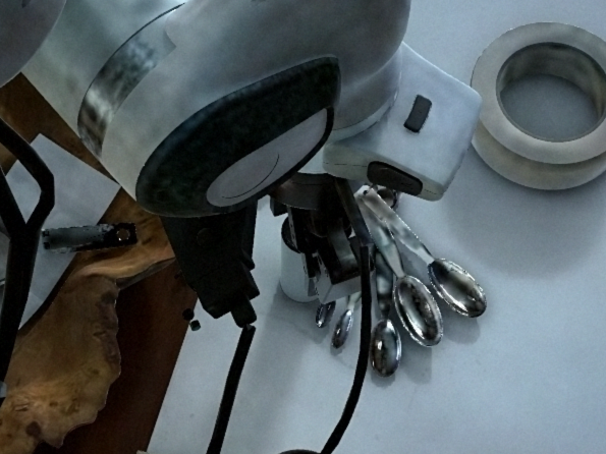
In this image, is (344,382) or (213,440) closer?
(213,440)

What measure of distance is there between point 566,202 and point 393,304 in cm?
14.6

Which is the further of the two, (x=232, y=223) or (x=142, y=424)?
(x=142, y=424)

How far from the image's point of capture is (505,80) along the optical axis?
1.158m

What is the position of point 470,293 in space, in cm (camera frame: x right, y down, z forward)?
(11.3, 4.5, 109.4)

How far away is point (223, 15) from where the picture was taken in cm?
71.9

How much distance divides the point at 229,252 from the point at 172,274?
0.268 m

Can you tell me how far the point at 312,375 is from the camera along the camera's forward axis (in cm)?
107.1

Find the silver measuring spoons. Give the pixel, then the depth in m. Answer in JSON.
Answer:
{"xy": [465, 299], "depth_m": 1.093}

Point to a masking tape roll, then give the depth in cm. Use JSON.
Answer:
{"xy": [586, 155], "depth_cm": 110.1}

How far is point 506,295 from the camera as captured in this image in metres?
1.098

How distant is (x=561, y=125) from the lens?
45.51 inches

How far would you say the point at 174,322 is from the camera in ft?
3.560

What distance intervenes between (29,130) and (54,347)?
0.533 feet

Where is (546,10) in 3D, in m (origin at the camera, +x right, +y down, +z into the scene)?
(0.180, -0.160, 1.198)

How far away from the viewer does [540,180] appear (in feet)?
3.676

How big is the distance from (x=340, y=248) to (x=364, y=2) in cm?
22.6

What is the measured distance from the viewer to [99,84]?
731 mm

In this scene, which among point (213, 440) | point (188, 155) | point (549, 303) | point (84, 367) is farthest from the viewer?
point (549, 303)
